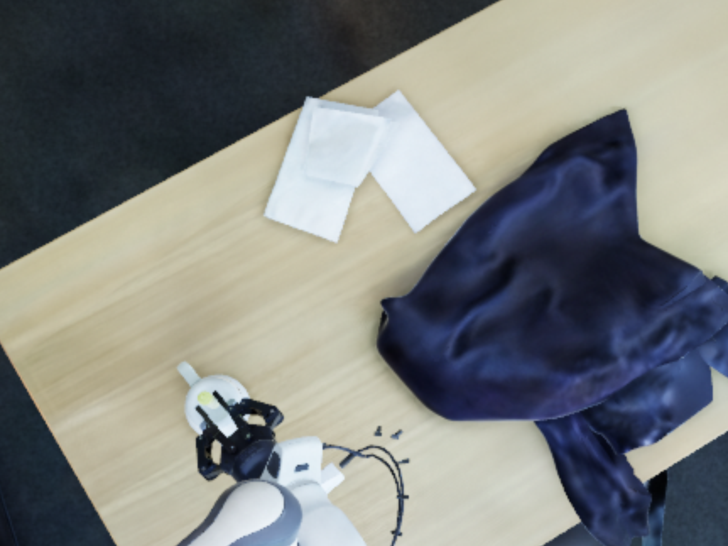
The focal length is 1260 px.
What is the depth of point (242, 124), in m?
2.66
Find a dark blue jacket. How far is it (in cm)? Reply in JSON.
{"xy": [605, 313], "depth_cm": 189.5}
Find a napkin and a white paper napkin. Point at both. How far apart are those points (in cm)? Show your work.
Napkin: at (336, 132), depth ≈ 190.2 cm
White paper napkin: at (406, 174), depth ≈ 193.7 cm
Gap in the image plane ≈ 11.8 cm
Depth gap = 193.7 - 190.2 = 3.5 cm
Straight-line distance = √(gap in the image plane² + depth gap²) = √(11.8² + 3.5²) = 12.3 cm
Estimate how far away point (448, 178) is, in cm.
194.1
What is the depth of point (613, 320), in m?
1.89
